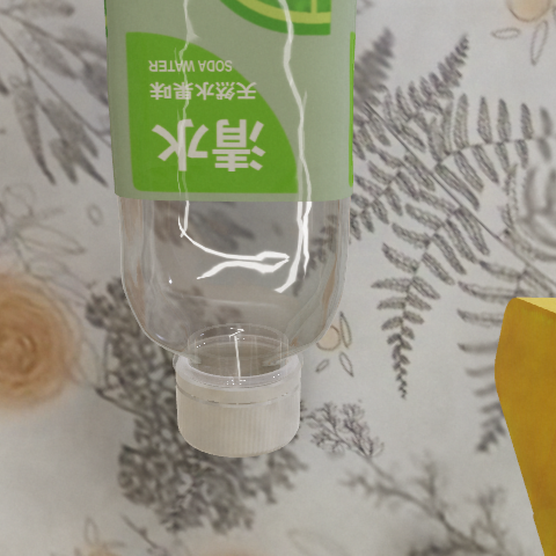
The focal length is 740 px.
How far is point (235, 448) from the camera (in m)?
0.171
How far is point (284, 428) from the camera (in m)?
0.174
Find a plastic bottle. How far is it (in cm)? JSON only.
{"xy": [271, 141], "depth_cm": 14.0}
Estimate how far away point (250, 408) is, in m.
0.168
